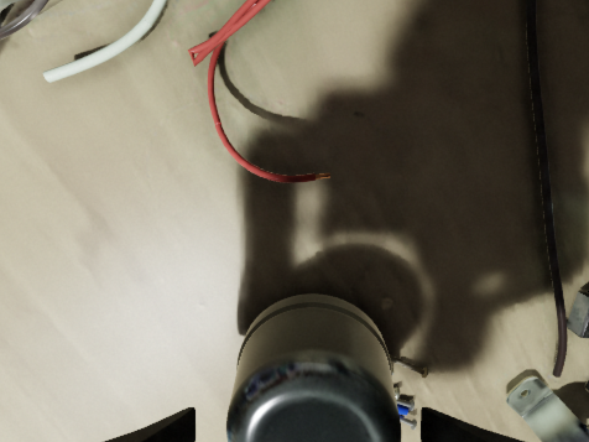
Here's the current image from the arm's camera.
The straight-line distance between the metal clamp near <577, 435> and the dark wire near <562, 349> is 4.0 cm.
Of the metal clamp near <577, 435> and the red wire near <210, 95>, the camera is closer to the red wire.
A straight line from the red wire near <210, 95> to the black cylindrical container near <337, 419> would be 12.6 cm long.
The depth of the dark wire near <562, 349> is 16.6 cm.
